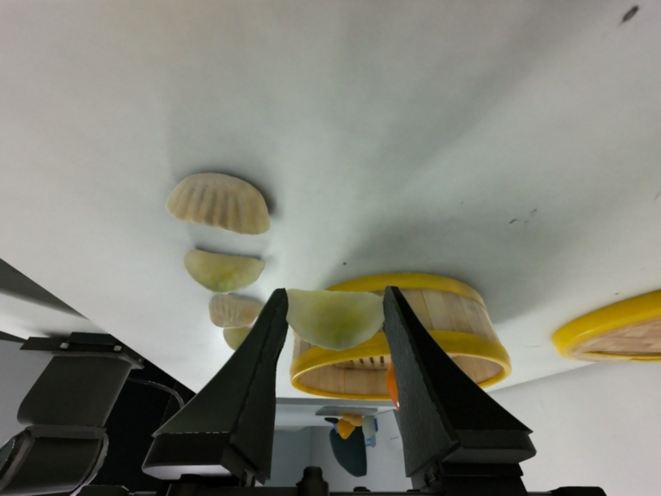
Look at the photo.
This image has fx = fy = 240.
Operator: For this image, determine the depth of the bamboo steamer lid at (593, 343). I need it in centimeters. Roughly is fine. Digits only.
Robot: 28
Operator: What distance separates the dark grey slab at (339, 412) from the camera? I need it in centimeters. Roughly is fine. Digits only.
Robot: 105
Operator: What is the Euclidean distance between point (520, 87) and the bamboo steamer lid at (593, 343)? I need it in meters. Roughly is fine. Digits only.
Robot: 0.35
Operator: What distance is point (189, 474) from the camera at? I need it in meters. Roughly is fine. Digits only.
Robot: 0.06
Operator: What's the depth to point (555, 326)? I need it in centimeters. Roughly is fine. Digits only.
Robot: 30
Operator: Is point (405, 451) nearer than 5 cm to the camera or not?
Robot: No
